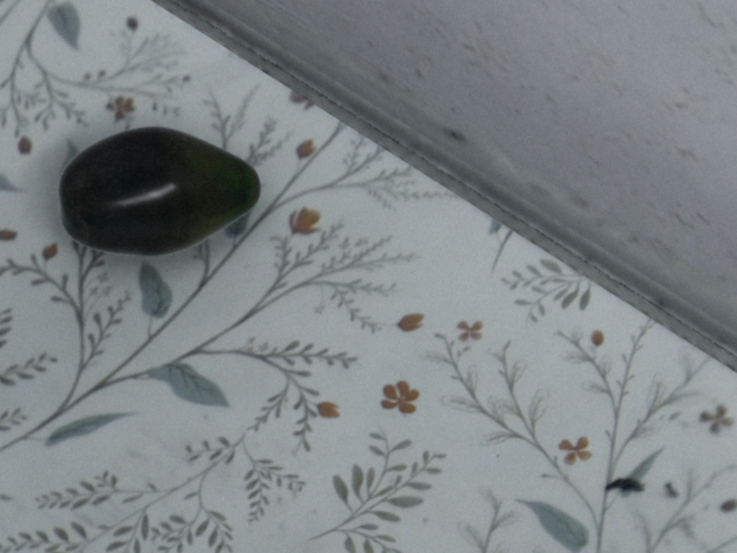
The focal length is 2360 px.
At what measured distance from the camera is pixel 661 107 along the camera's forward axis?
1.04m

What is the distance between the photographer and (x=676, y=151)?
41.56 inches

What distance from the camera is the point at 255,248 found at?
3.521 feet

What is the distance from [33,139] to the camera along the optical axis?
3.667 ft

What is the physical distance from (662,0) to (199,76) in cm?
25.2

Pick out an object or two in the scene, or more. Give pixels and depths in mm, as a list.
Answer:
- dark green avocado (172,201): 1034 mm

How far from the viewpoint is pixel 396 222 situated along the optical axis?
1.08m

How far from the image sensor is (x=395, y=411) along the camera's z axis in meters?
1.02

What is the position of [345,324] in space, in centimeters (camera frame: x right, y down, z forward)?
(-1.0, 2.1, 104.6)

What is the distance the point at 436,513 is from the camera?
0.99 metres

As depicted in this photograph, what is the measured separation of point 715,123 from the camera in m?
1.02

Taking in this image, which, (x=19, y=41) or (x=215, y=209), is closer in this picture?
(x=215, y=209)

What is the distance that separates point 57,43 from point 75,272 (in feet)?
0.46

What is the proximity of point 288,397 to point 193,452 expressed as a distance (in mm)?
48

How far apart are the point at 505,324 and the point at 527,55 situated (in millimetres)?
132

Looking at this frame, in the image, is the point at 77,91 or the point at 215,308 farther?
the point at 77,91

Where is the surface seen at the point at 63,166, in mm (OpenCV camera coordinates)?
(-143, -51, 1107)
